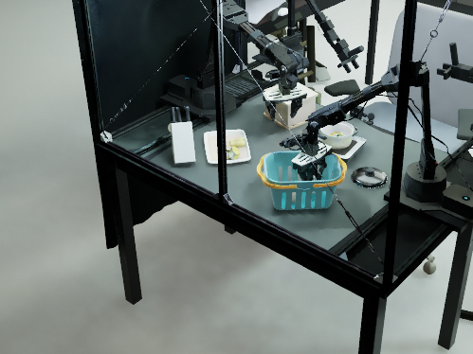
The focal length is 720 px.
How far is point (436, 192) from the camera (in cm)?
221.4
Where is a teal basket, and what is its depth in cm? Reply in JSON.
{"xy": [325, 197], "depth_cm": 222.3}
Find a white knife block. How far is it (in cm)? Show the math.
Position in the image: (187, 154)
Endpoints: (180, 122), (184, 164)
Span in pixels = √((184 − 180)² + (164 − 122)²) = 42 px
True span ≈ 14.4 cm
Distance = focal length × true span ÷ span in pixels = 720 × 14.4 ÷ 42 = 246.9 cm
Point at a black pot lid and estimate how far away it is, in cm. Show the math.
Position in the image: (379, 179)
Endpoints: (350, 177), (386, 177)
Span in pixels = 386 − 350 = 36 px
True span ≈ 11.8 cm
Distance = focal length × true span ÷ span in pixels = 720 × 11.8 ÷ 36 = 236.0 cm
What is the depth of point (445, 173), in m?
2.237
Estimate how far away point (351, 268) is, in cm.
200.3
